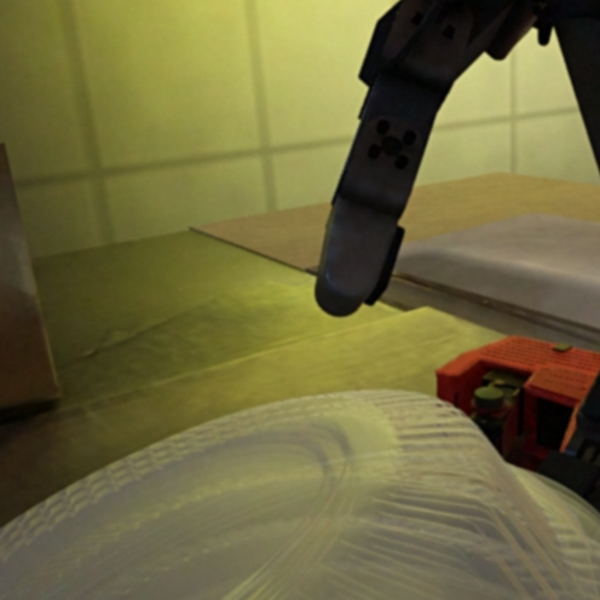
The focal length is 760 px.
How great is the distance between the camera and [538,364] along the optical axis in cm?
41.2

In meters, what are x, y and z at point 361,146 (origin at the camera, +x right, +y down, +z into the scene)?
(0.018, -0.044, 0.218)

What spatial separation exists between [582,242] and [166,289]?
47.6 cm

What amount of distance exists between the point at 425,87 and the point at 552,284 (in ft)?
1.760

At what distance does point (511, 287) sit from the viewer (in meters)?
0.728

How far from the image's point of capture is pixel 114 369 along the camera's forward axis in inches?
23.63

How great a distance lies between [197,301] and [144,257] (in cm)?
23.6

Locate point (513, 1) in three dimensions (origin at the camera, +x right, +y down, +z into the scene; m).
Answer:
(0.069, -0.095, 0.241)

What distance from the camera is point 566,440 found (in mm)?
329

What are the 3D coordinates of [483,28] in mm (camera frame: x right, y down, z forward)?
(57, -84, 236)

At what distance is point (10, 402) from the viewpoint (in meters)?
0.528

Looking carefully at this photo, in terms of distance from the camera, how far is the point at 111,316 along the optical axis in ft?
2.418

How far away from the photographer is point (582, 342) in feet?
1.969

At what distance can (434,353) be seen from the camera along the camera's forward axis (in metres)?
0.555

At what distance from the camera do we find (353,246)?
0.216m

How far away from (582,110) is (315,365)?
1.080 feet
